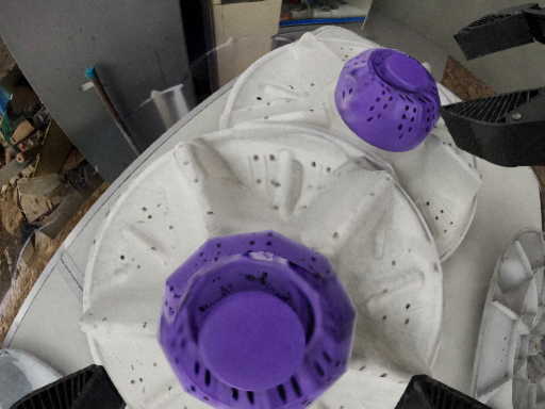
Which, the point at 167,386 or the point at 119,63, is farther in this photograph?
the point at 119,63

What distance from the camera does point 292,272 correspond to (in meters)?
0.090

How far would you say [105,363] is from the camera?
0.142 meters

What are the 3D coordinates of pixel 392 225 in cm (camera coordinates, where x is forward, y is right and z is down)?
(18.6, 9.9, 1.7)

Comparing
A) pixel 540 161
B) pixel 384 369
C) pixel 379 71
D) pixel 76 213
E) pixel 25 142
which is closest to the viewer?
pixel 540 161

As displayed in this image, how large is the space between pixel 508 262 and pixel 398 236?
159mm

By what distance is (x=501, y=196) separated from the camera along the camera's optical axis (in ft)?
0.888

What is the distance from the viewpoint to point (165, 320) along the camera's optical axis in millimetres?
87

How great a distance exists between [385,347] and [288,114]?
200 millimetres

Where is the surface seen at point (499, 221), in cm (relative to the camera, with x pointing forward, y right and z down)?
(25.1, 33.7, 2.4)

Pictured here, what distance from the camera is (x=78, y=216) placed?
884 millimetres

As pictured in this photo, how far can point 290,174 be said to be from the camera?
0.195m

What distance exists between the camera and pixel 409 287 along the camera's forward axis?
0.166m

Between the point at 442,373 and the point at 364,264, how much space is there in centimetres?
16.8

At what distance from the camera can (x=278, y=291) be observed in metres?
0.091

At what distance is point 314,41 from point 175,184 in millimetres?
217

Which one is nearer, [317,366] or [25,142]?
[317,366]
